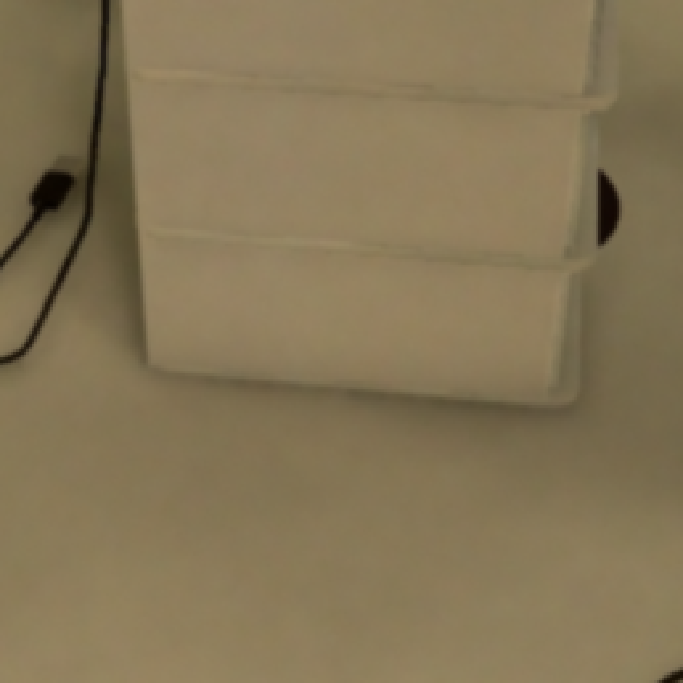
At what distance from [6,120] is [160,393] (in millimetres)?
211

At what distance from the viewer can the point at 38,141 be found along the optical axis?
2.337 ft

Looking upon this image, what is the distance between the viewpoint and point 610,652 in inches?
19.70

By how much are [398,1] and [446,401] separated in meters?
0.168

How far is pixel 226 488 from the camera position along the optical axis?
0.548m

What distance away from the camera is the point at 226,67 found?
0.501 m

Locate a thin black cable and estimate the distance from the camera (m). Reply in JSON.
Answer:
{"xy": [59, 181], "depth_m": 0.672}

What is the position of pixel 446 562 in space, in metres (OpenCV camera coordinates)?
(0.034, 0.072, 0.526)

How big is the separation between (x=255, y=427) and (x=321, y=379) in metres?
0.033

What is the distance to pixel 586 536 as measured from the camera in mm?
536

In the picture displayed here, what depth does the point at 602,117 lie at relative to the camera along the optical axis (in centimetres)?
73.5

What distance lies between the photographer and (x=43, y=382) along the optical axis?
1.924 ft

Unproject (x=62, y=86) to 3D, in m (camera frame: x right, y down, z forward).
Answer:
(-0.139, -0.127, 0.751)

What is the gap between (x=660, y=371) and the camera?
599mm
